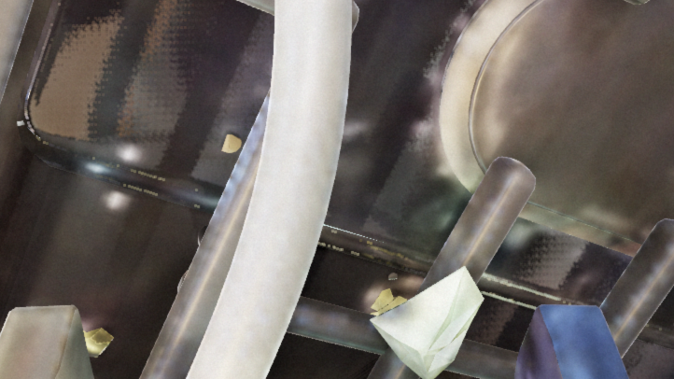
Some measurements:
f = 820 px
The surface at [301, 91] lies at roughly 0.112 m from the camera.
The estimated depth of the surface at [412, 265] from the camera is 0.253 m.
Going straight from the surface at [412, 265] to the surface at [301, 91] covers 0.149 m.
